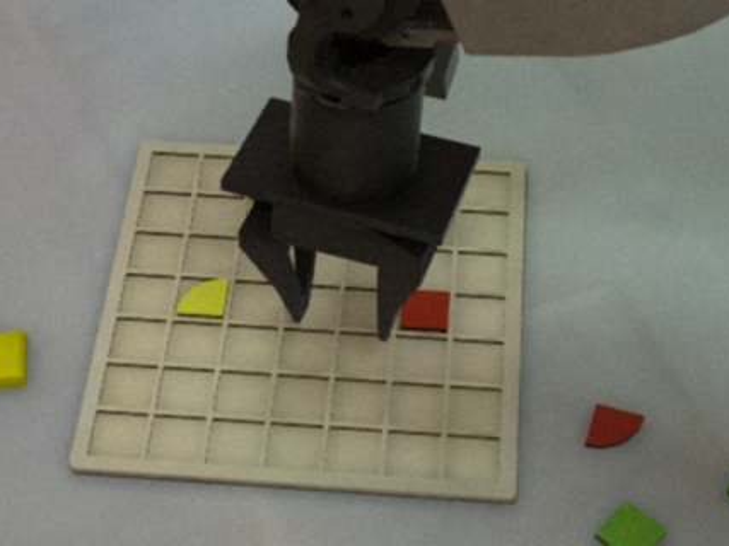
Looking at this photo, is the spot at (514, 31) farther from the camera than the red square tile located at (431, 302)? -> No.
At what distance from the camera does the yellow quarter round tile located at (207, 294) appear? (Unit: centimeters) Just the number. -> 90.4
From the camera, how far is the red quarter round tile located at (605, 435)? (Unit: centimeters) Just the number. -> 85.1
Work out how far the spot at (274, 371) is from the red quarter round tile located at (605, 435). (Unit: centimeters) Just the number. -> 17.0
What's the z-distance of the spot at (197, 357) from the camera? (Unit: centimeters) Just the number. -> 88.3
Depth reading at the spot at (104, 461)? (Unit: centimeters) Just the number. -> 84.0
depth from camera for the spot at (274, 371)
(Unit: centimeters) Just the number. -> 87.4
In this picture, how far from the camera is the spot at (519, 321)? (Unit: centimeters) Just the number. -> 89.4
